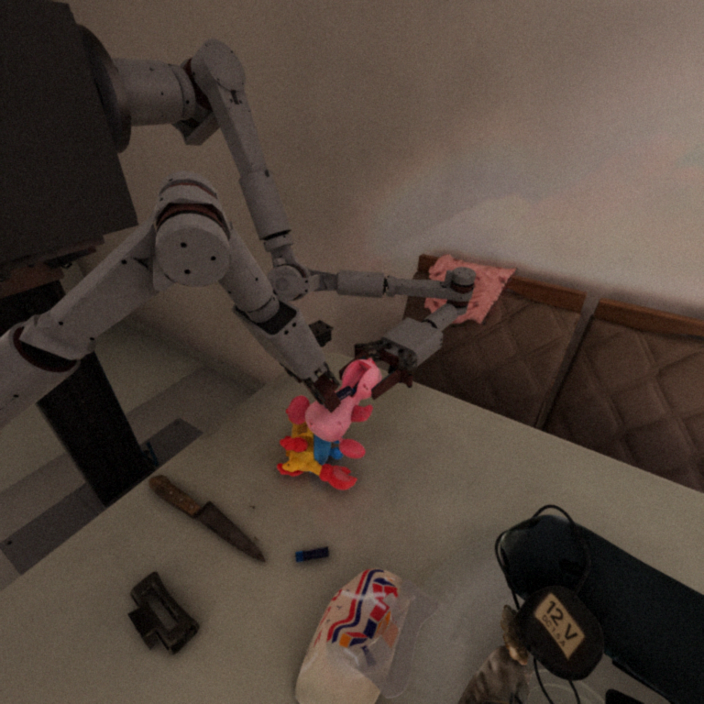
How far is the white sugar bag @ <372, 651> from where the picture was taken? No need to be exact. Spell it out. Answer: Thirty-six centimetres
Which is nearer in depth, point <108, 581> or the knife @ <177, 499>? Answer: Point <108, 581>
How distant is the knife @ <177, 499> from the black charger @ <565, 620>? No need to be exact. Spell it out. Answer: Fifty-eight centimetres
closer one? point <118, 411> / the pink toy animal @ <314, 420> Answer: The pink toy animal @ <314, 420>
The black charger @ <565, 620> is how far from the camera? No need to be exact. Spell it out. Answer: Forty-four centimetres
What is the distance between the camera and the black hair clip @ <180, 635>? No need to be exact. Spell it out. Answer: Forty-six centimetres
